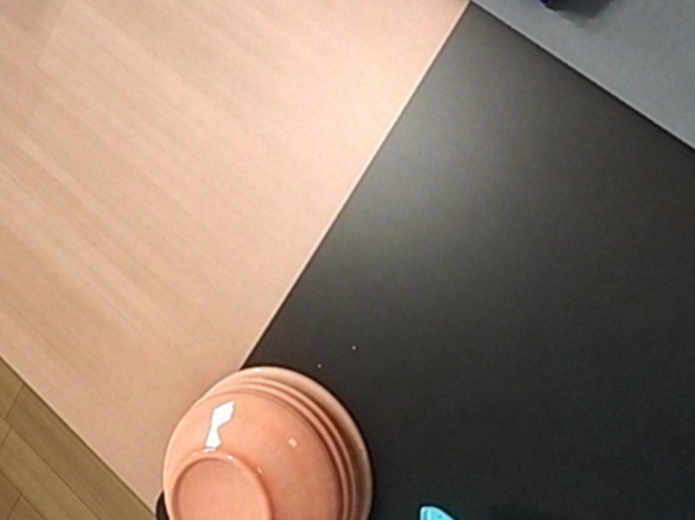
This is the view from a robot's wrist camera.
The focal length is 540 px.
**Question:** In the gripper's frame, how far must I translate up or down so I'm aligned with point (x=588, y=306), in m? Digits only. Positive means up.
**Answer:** 0.08

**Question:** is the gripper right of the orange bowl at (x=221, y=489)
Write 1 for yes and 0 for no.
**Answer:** 1

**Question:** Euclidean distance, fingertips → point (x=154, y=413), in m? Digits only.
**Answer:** 0.15

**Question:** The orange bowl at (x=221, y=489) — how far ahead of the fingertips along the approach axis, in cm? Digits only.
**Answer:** 2

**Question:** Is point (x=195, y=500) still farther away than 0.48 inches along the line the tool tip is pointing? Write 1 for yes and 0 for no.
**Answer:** 1

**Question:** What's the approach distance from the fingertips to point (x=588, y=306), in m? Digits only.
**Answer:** 0.02

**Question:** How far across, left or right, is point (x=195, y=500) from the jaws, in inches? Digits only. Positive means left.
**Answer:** 3

